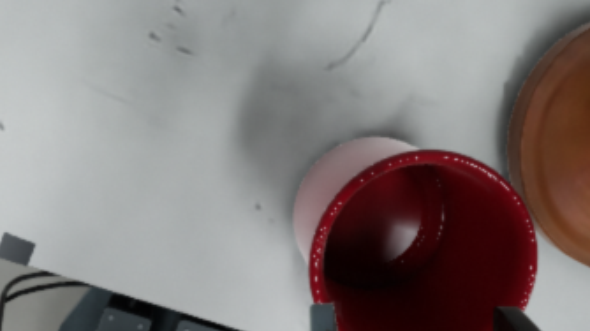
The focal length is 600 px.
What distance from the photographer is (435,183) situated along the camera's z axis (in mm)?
348

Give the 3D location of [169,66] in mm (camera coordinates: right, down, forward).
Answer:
(-68, -54, 318)

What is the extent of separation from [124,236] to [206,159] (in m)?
0.063

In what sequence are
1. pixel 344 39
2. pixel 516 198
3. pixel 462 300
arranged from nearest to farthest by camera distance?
1. pixel 516 198
2. pixel 462 300
3. pixel 344 39

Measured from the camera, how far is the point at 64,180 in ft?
1.052

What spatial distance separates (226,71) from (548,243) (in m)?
0.211

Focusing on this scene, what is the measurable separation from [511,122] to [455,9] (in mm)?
70

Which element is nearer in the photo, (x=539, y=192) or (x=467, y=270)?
(x=467, y=270)

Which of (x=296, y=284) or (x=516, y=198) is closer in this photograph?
(x=516, y=198)

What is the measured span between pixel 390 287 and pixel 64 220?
18.6 cm

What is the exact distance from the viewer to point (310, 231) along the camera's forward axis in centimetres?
28.5

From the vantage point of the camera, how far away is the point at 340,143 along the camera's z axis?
339mm

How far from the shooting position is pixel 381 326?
0.302 meters

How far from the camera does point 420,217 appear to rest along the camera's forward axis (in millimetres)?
350

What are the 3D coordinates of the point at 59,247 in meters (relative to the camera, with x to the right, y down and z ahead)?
(-0.130, 0.045, 0.327)

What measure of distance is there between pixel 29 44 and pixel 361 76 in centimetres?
18.0

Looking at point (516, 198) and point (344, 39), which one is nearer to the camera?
point (516, 198)

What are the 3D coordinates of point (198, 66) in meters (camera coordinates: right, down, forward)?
(-0.053, -0.054, 0.320)

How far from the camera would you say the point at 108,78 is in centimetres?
31.5

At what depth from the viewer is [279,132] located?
33.3 centimetres

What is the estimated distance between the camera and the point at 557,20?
1.133 ft

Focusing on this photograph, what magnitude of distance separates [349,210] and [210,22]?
130 mm

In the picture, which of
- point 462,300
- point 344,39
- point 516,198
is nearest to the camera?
point 516,198
